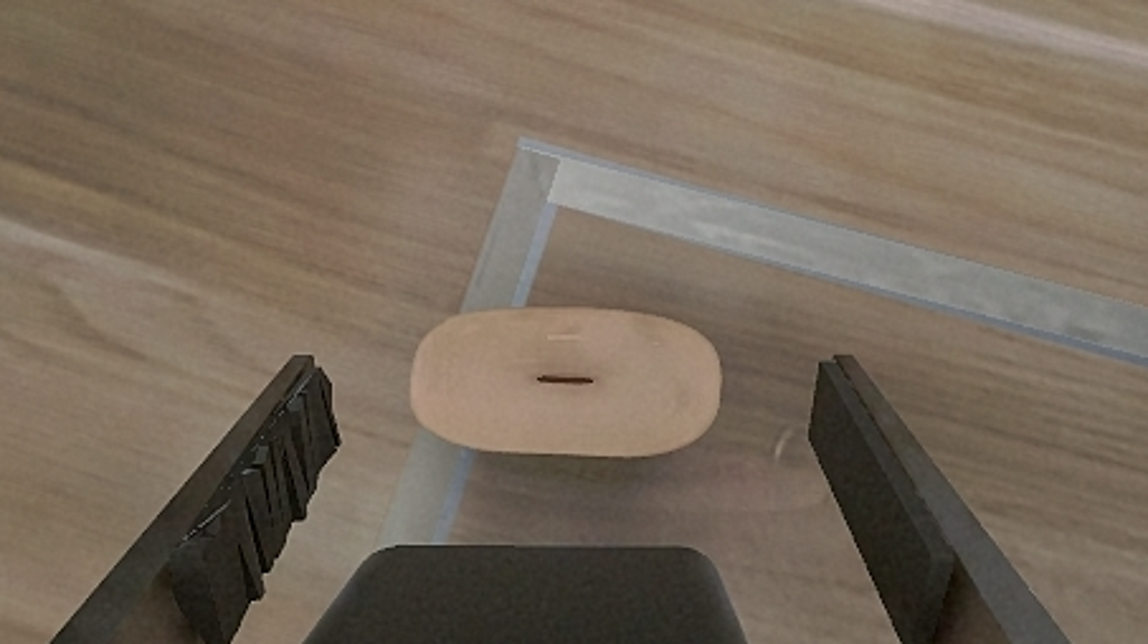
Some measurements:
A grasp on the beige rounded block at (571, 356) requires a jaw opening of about 2.9 cm.
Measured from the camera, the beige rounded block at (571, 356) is 13.3 cm away.
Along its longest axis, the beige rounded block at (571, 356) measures 6.2 cm.
